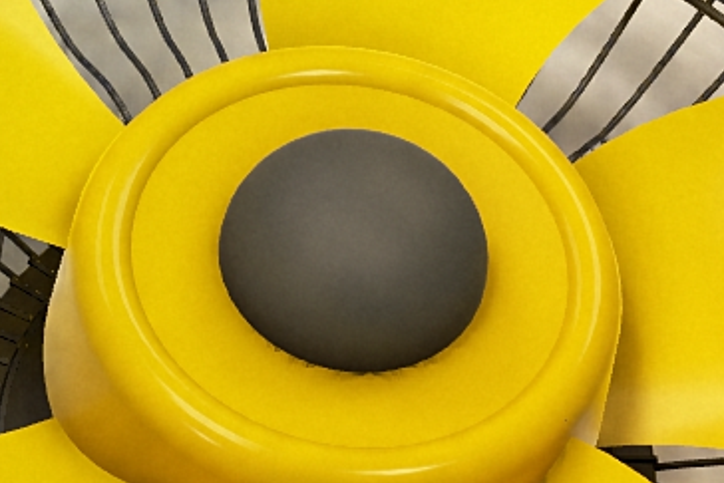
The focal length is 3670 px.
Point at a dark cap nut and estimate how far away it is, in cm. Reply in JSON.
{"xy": [370, 261], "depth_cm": 48.5}
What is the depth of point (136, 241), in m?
0.498
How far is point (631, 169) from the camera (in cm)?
52.5
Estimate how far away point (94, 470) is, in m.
0.498
